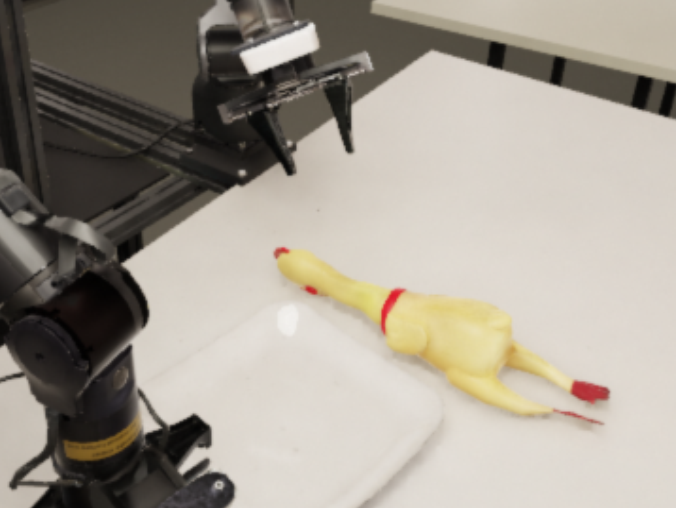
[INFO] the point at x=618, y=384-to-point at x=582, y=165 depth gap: 343mm
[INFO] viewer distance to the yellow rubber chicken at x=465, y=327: 793mm
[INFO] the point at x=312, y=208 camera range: 1069mm
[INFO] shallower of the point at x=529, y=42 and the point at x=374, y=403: The point at x=374, y=403
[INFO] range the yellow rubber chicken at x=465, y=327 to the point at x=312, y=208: 340mm
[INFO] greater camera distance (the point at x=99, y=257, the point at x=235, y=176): The point at x=235, y=176
